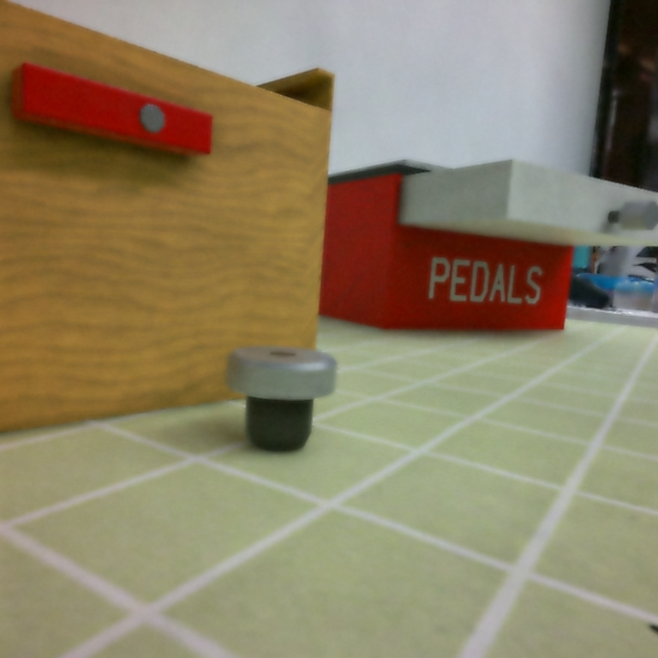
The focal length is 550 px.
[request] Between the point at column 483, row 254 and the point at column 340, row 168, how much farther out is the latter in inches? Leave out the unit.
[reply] 11.7
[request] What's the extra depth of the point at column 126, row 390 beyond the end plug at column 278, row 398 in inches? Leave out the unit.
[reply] 1.2
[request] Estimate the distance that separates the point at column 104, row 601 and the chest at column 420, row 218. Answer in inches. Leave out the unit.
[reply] 15.3
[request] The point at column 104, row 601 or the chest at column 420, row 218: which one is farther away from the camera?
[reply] chest at column 420, row 218
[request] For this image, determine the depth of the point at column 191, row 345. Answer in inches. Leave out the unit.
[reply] 7.2
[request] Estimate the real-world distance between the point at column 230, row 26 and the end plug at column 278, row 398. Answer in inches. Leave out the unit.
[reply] 22.8
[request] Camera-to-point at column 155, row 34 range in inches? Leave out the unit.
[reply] 20.4
